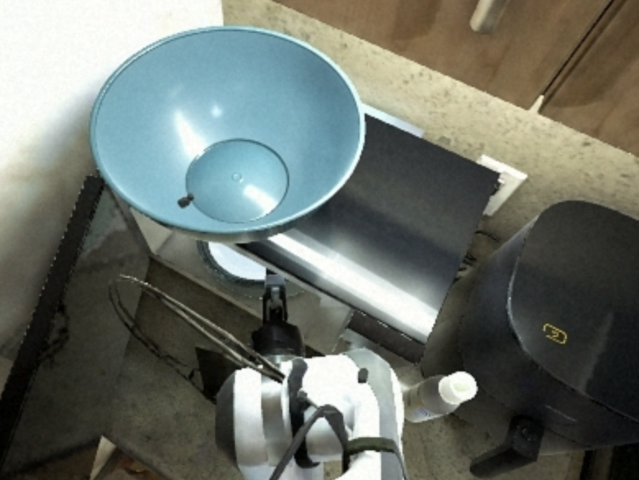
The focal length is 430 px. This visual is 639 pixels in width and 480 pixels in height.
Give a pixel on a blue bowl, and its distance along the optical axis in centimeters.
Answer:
(239, 143), 59.4 centimeters

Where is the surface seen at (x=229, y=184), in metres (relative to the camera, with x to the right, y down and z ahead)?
(-0.120, -0.073, 0.555)

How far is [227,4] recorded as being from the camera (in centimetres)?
67.8

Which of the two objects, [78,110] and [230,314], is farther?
[230,314]

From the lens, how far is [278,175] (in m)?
0.576

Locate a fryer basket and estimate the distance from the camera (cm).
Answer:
[518,439], 57.2 cm

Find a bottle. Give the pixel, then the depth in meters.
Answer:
(426, 400), 0.606 meters

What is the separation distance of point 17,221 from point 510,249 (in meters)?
0.648

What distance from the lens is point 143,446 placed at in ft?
2.132

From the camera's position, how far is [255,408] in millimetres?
381

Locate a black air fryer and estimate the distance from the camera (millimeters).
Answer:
(626, 349), 504 millimeters

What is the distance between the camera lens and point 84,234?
0.509 metres

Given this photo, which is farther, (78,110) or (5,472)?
(78,110)

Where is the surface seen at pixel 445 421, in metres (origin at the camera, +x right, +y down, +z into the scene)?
(0.209, 0.302, 0.724)

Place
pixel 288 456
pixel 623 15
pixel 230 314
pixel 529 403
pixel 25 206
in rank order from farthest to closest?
pixel 230 314 → pixel 529 403 → pixel 25 206 → pixel 288 456 → pixel 623 15

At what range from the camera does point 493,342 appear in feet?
1.779

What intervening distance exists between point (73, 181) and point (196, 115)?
0.639ft

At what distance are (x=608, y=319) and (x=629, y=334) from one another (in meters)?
0.026

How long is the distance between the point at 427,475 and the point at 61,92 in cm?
74.8

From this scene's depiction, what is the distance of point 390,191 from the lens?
0.591 meters

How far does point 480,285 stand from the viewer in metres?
0.641
